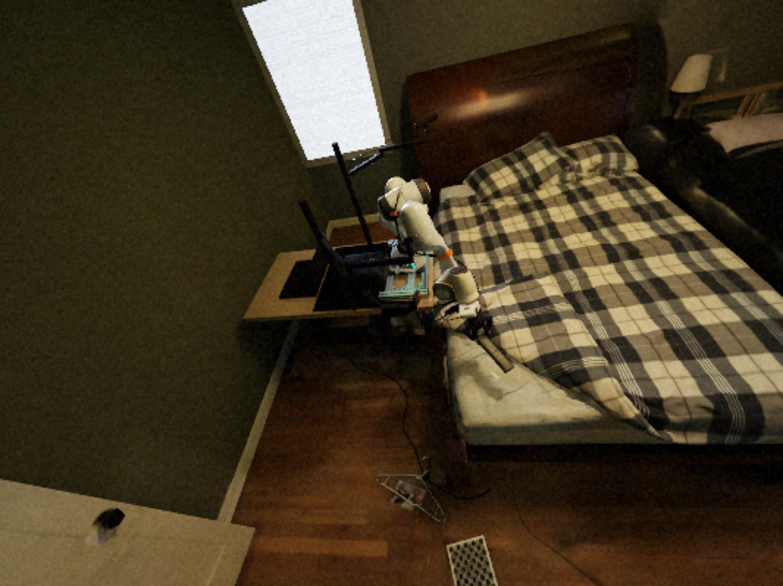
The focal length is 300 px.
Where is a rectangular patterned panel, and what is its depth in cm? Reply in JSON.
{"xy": [469, 560], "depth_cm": 138.9}
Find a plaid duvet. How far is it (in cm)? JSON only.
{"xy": [694, 353], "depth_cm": 121.2}
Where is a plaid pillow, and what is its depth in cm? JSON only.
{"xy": [528, 162], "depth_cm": 226.6}
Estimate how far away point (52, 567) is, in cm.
87.9
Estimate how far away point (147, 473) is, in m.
1.334
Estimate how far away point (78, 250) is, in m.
1.169
